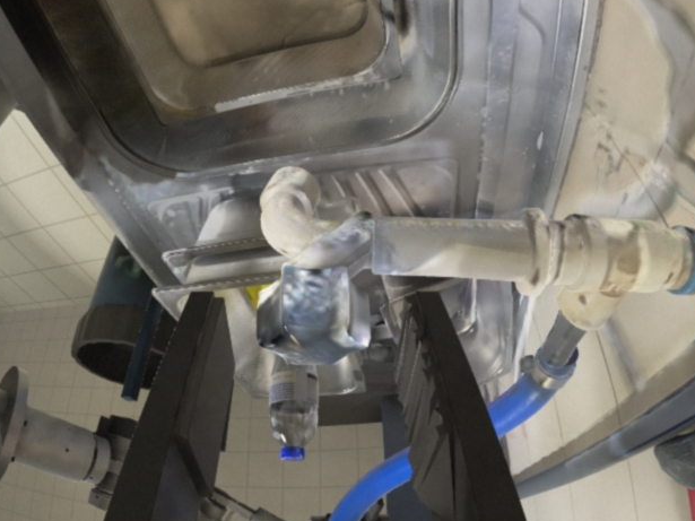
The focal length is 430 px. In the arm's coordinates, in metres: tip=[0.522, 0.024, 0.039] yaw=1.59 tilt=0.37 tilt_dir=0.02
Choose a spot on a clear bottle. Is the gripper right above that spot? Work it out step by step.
Clear bottle: pixel (285, 415)
Spot straight below the gripper: (314, 307)
Gap right in the image ≈ -0.035 m
Gap up in the image ≈ -0.406 m
Image right, in the arm's axes = (cos(yaw), sin(yaw)) = (cos(1.59), sin(1.59)) = (-0.019, 1.000)
Image up, in the arm's axes = (-sin(yaw), cos(yaw)) = (-1.000, -0.019)
Move = gap right × image right + gap up × image up = -0.035 × (-0.019, 1.000) + (-0.406) × (-1.000, -0.019) = (0.407, -0.027) m
Goal = tip + move = (0.522, 0.024) + (0.407, -0.027) = (0.929, -0.003) m
Distance to move = √(0.407² + (-0.027)²) = 0.408 m
Lined up (within 0.02 m)? 0.408 ≥ 0.02, so no
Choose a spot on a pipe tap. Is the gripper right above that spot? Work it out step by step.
Pipe tap: pixel (532, 255)
Spot straight below the gripper: (314, 307)
Gap right in the image ≈ 0.066 m
Gap up in the image ≈ 0.014 m
Image right, in the arm's axes = (cos(yaw), sin(yaw)) = (cos(1.59), sin(1.59)) = (-0.019, 1.000)
Image up, in the arm's axes = (-sin(yaw), cos(yaw)) = (-1.000, -0.019)
Move = gap right × image right + gap up × image up = 0.066 × (-0.019, 1.000) + 0.014 × (-1.000, -0.019) = (-0.015, 0.066) m
Goal = tip + move = (0.522, 0.024) + (-0.015, 0.066) = (0.507, 0.090) m
Distance to move = √((-0.015)² + 0.066²) = 0.068 m
Lined up (within 0.02 m)? 0.068 ≥ 0.02, so no
